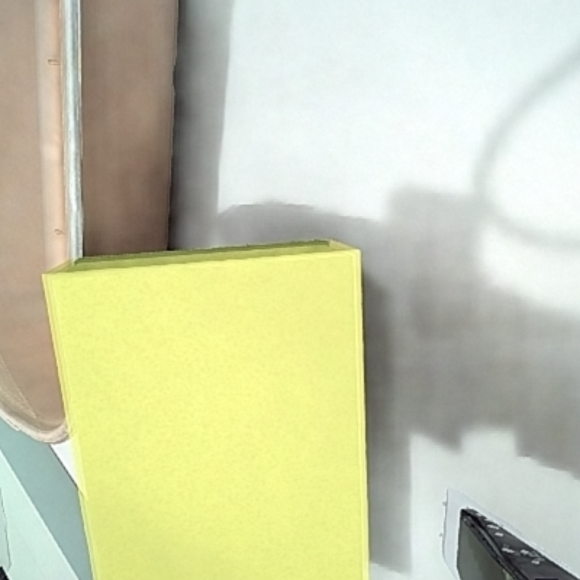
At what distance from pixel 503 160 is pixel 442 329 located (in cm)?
4.3

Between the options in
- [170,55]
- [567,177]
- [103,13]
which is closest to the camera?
[567,177]

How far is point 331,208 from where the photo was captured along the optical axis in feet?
0.468

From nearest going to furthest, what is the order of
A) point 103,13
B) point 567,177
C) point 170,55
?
point 567,177
point 103,13
point 170,55

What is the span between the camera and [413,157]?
0.126 m

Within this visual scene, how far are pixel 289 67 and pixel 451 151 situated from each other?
52mm

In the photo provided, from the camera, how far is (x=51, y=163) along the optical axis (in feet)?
0.709

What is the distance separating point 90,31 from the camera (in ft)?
0.415

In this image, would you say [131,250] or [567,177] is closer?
[567,177]

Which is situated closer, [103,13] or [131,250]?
[103,13]

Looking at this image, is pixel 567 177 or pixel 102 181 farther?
pixel 102 181

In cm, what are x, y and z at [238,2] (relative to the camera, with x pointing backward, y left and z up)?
(-14.8, 1.5, 8.3)

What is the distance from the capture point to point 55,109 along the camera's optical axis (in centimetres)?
20.8

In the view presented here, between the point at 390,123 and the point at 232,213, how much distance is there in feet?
0.196

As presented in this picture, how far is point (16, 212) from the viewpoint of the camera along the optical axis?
0.216 m

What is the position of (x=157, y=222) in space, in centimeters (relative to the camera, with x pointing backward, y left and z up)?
(-17.1, 4.6, 2.3)

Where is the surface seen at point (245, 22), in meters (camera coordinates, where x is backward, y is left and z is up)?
(-0.148, 0.013, 0.077)

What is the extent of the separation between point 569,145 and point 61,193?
0.638 feet

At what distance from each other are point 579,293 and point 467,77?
0.053m

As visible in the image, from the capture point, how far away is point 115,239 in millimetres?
153

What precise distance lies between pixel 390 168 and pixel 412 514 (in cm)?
9.8

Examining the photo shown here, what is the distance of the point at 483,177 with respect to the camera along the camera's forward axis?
0.386 feet

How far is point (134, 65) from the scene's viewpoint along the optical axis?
5.64 inches
